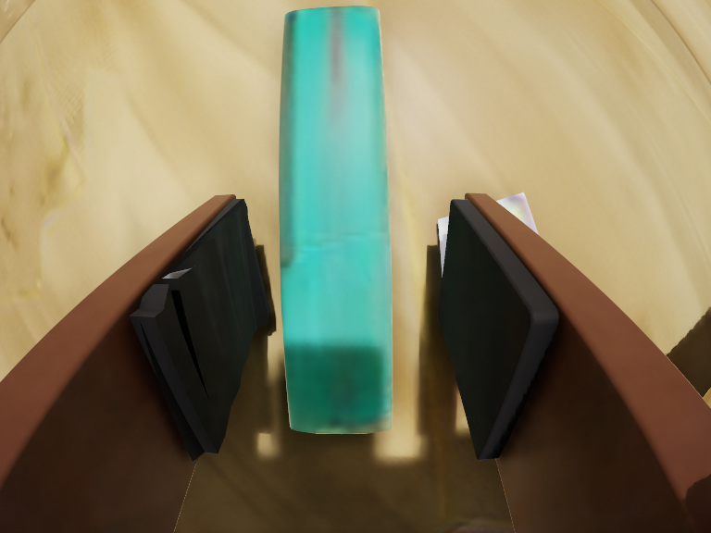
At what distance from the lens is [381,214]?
0.222 feet

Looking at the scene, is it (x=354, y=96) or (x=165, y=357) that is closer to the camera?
(x=165, y=357)

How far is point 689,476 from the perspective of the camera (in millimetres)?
12

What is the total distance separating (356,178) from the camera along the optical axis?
6.7 centimetres

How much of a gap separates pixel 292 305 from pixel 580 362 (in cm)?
5.3

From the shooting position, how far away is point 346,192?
67 millimetres

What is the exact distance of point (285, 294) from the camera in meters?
0.069

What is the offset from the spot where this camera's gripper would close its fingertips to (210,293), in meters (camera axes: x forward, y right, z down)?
(-0.022, -0.019, 0.005)

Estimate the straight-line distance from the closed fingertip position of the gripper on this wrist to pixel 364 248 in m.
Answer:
0.004

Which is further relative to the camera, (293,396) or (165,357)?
(293,396)

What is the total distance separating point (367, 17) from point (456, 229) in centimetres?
5.2

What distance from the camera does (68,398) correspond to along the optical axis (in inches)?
0.80

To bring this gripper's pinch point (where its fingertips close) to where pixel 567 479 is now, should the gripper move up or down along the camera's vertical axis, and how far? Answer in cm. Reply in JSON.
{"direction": "down", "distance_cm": 2.1}

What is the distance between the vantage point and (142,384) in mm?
31

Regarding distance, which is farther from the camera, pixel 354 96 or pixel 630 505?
pixel 354 96

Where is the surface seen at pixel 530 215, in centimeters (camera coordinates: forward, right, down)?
(7.6, 4.1, -1.2)

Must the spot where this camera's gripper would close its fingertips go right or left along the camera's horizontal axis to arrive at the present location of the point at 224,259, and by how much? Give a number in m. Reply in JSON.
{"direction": "left", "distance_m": 0.019}

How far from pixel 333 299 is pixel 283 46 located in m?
0.056

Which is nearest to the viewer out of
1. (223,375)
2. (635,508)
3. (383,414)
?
(635,508)

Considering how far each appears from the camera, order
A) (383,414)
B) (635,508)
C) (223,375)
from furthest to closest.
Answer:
1. (383,414)
2. (223,375)
3. (635,508)

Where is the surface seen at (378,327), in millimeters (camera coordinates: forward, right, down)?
(68, 4, 12)

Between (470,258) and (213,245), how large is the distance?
36 millimetres

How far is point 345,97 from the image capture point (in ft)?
0.217

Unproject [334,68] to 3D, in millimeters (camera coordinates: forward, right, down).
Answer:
(66, -4, -41)

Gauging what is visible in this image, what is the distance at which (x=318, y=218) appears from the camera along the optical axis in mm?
67

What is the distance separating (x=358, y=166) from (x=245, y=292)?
0.032 metres
